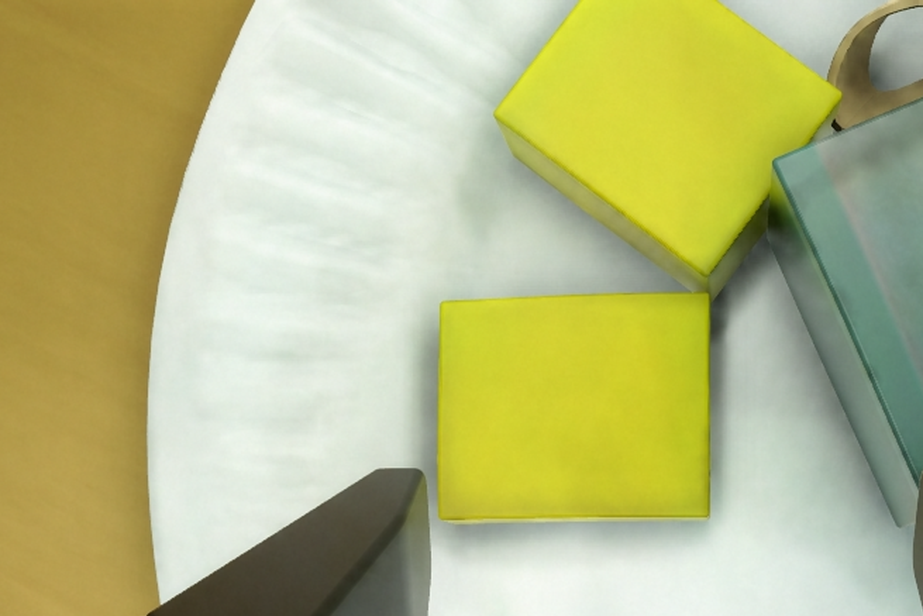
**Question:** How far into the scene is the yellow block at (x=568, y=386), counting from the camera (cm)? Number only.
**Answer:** 15.7

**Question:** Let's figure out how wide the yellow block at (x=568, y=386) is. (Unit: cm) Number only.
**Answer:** 3.3

